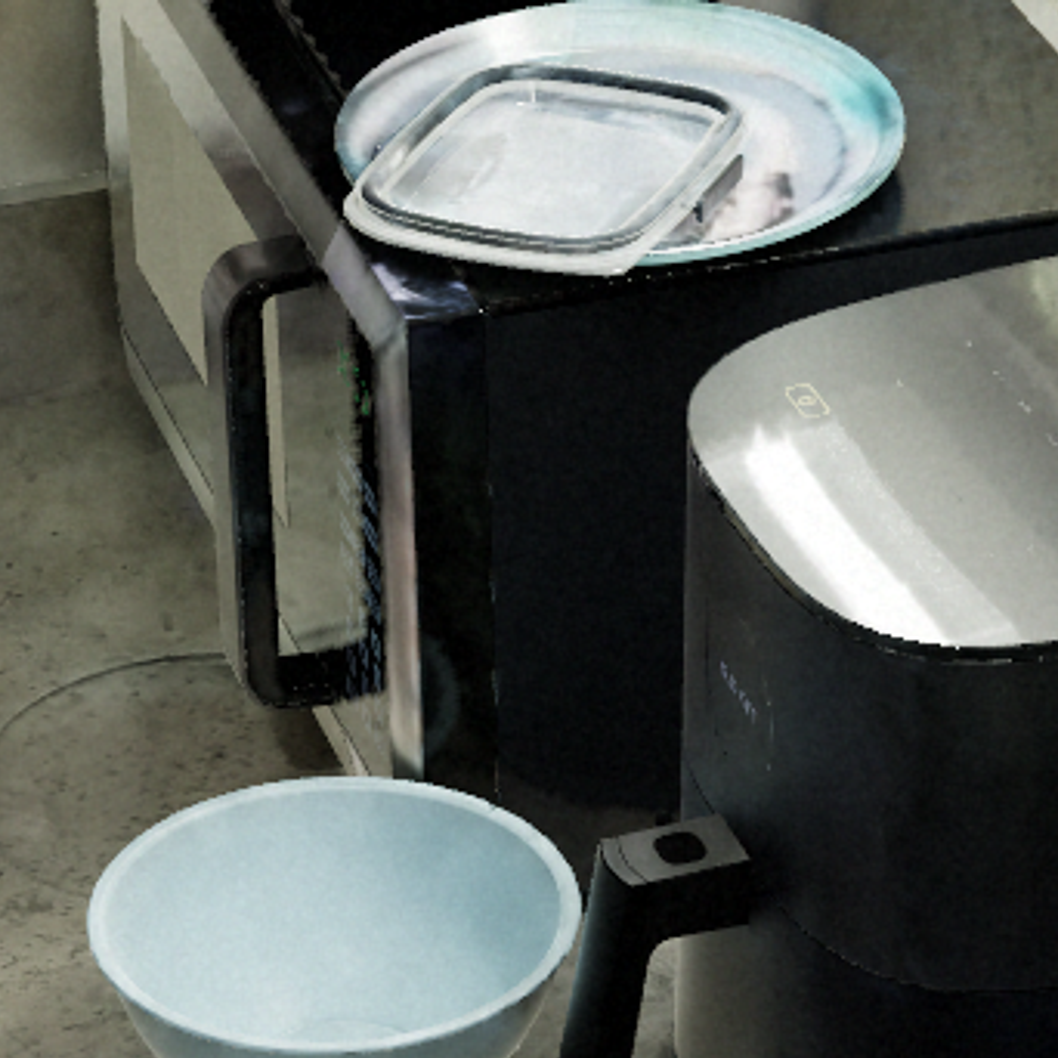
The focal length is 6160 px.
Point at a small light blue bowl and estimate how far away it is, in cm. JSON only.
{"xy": [443, 945], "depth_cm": 238.1}
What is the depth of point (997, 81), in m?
2.451
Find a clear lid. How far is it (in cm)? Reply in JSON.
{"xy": [422, 190], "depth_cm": 234.5}
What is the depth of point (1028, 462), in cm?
216.4
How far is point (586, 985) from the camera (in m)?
2.220
